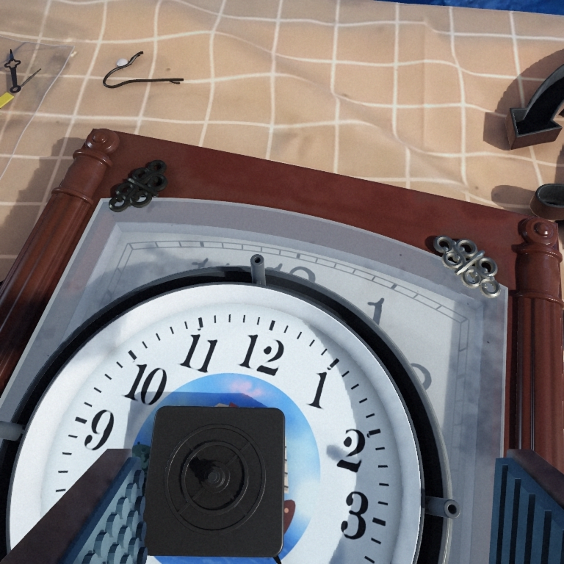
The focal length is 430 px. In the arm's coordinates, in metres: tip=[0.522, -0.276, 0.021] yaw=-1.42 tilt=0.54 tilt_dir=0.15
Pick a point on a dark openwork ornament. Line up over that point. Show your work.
Dark openwork ornament: at (130, 196)
Where the gripper would land: (298, 483)
Offset right in the image: about -0.095 m
Offset up in the image: about 0.152 m
Image right, in the arm's axes = (cos(yaw), sin(yaw)) = (cos(-1.42), sin(-1.42)) = (0.150, -0.989)
Image up, in the arm's axes = (-sin(yaw), cos(yaw)) = (0.989, 0.150)
Move = offset right * image right + offset up * image up = -0.095 * (0.150, -0.989) + 0.152 * (0.989, 0.150) = (0.136, 0.117) m
Goal = tip + move = (0.522, -0.276) + (0.136, 0.117) = (0.658, -0.159) m
Distance to move = sqrt(0.136^2 + 0.117^2) = 0.179 m
Lined up already (within 0.02 m)? 0.179 >= 0.02, so no
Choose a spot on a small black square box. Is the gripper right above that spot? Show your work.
Small black square box: at (214, 510)
Where the gripper would land: (298, 483)
Offset right in the image: about -0.033 m
Offset up in the image: about -0.009 m
Image right, in the arm's axes = (cos(yaw), sin(yaw)) = (cos(-1.42), sin(-1.42)) = (0.150, -0.989)
Image up, in the arm's axes = (-sin(yaw), cos(yaw)) = (0.989, 0.150)
Move = offset right * image right + offset up * image up = -0.033 * (0.150, -0.989) + (-0.009) * (0.989, 0.150) = (-0.014, 0.031) m
Goal = tip + move = (0.522, -0.276) + (-0.014, 0.031) = (0.508, -0.245) m
Distance to move = sqrt((-0.014)^2 + 0.031^2) = 0.034 m
Lined up (within 0.02 m)? 0.034 >= 0.02, so no
